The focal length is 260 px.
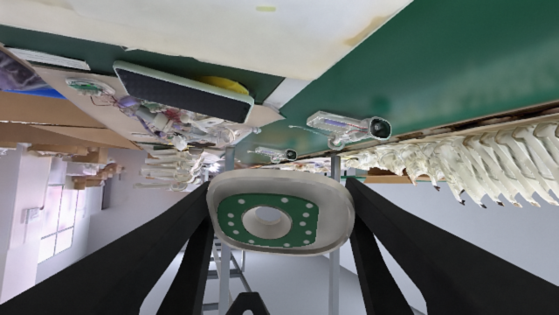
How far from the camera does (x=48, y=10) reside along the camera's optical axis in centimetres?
20.7

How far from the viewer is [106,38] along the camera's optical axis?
0.247 meters

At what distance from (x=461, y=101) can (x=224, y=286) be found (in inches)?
34.73

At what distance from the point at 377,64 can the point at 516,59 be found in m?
0.156

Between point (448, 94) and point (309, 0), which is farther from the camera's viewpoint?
point (448, 94)

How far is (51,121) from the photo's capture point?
72.3cm

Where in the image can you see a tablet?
(188, 94)

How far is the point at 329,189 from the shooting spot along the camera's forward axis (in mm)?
90

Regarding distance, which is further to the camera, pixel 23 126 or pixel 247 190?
pixel 23 126

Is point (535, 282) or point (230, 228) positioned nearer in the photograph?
point (535, 282)

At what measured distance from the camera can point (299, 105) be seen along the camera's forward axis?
52.2 cm

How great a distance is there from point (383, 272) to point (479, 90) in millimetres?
443

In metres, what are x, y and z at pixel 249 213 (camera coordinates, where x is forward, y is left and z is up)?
(0.102, 0.012, -0.022)

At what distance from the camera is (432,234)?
0.063m

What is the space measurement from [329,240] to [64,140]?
134.7cm

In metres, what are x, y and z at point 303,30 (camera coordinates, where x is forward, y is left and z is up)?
(0.219, -0.020, 0.107)

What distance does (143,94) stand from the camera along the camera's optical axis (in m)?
0.349

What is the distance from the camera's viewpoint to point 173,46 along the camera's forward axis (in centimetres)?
25.6

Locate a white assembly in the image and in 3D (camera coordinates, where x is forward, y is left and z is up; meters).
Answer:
(377, 128), at (0.571, -0.216, 0.064)
